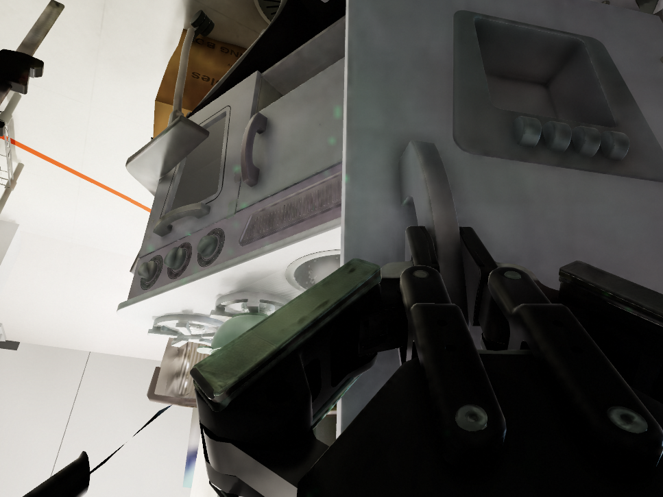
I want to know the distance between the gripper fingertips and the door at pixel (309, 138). 42.2 cm
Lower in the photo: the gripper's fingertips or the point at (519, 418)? the point at (519, 418)
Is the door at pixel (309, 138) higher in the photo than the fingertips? yes
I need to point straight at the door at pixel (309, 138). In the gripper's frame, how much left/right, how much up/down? left: 9.6 cm, down: 3.8 cm
